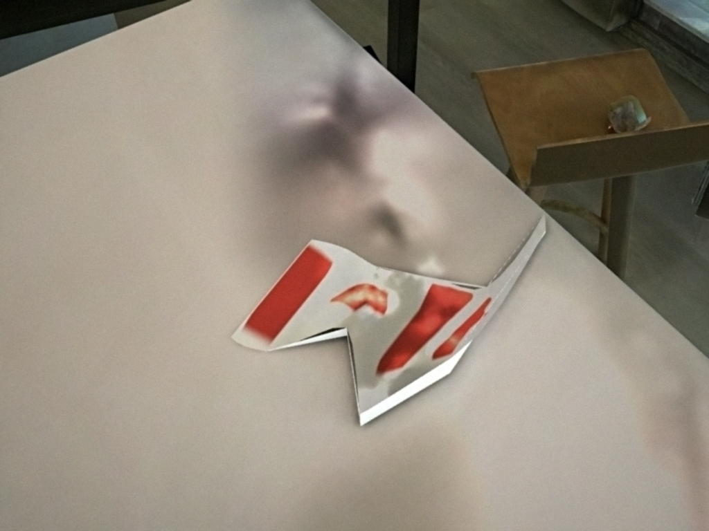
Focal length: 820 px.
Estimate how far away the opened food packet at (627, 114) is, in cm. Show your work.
Actual size ~ 6.4 cm
Endpoints: (607, 124), (641, 108)
Size in the image = sqrt((641 - 607)**2 + (124 - 108)**2) = 38 px
Distance from the camera = focal length * actual size / size in the image = 820 * 6.4 / 38 = 138.1 cm
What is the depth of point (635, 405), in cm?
79.4
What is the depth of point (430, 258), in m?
0.91
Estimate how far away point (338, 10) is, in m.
2.71
